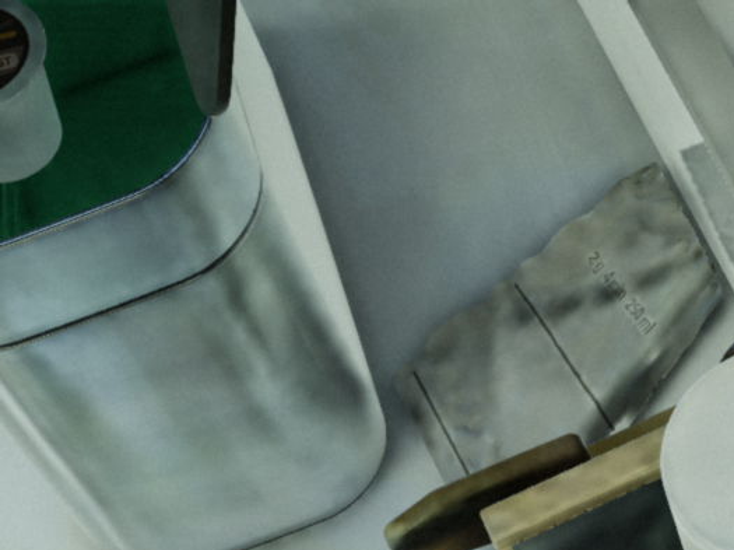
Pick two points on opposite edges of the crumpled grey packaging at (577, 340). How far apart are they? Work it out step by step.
Real span ≈ 13.0 cm
Edge pixels: (432, 460), (700, 240)
Apparent span = sqrt((700 - 432)^2 + (460 - 240)^2) = 347 px
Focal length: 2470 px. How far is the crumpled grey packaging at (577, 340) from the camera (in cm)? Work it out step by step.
Distance from the camera = focal length * real span / apparent span = 2470 * 13.0 / 347 = 92.5 cm
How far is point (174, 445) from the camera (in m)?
0.845
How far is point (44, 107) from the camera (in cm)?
82.9
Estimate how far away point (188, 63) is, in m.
0.746
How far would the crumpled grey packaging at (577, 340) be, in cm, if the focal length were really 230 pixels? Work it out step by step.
Distance from the camera = focal length * real span / apparent span = 230 * 13.0 / 347 = 8.6 cm
